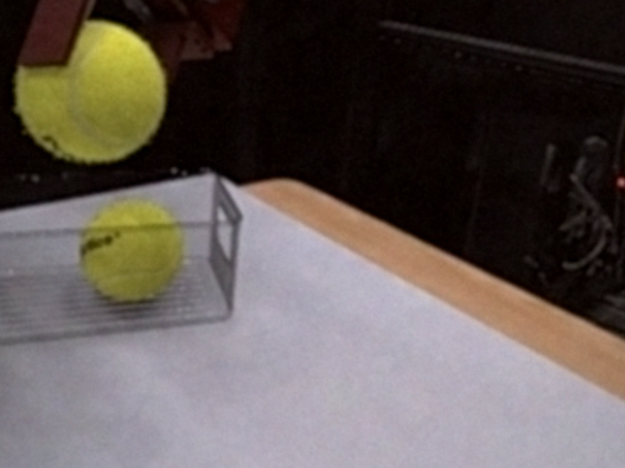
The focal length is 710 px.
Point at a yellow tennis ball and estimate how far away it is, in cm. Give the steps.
Position in the image: (127, 111)
Opposite edges: (34, 137), (156, 54)
Size in pixels = sqrt((156 - 34)^2 + (137 - 54)^2) = 148 px
Physical size ≈ 6.5 cm
Distance = focal length * physical size / size in pixels = 710 * 6.5 / 148 = 31.2 cm
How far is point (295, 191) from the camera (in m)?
0.77
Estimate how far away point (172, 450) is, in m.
0.35
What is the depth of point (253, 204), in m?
0.66
